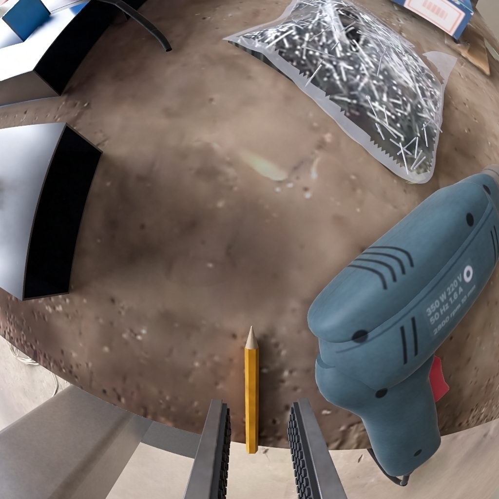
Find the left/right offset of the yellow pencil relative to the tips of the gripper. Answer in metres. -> 0.003m left
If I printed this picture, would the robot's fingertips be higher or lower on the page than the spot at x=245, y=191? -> Lower
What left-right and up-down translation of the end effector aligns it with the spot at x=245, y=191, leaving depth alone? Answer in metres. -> 0.007m left, then 0.097m up
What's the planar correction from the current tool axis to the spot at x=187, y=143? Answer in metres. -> 0.041m left, then 0.127m up
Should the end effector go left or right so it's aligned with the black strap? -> Left
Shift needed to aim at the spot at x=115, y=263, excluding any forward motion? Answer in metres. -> 0.083m left, then 0.057m up
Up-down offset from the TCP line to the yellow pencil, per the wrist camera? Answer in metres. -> 0.006m up
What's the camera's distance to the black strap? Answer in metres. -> Approximately 0.124m
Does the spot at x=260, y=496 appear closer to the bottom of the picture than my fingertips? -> Yes
